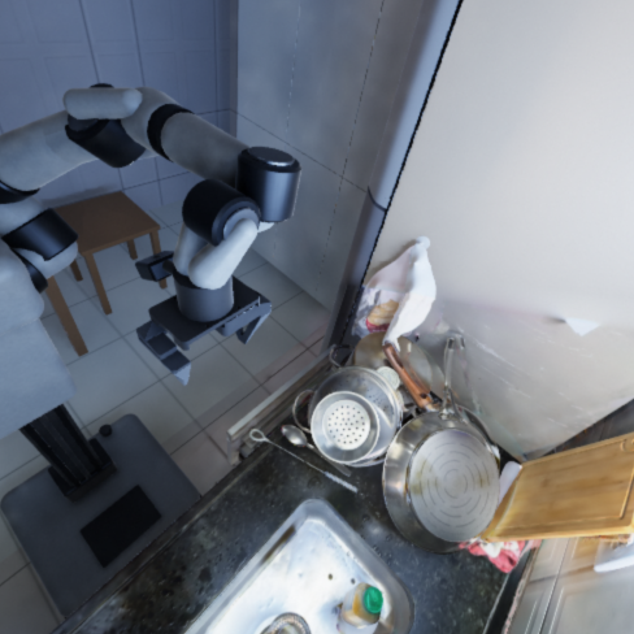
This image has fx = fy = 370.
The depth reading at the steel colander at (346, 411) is 29.8 inches.
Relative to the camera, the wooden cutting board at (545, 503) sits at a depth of 28.4 inches.
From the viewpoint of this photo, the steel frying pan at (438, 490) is 29.6 inches away.
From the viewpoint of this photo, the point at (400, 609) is 30.1 inches away.
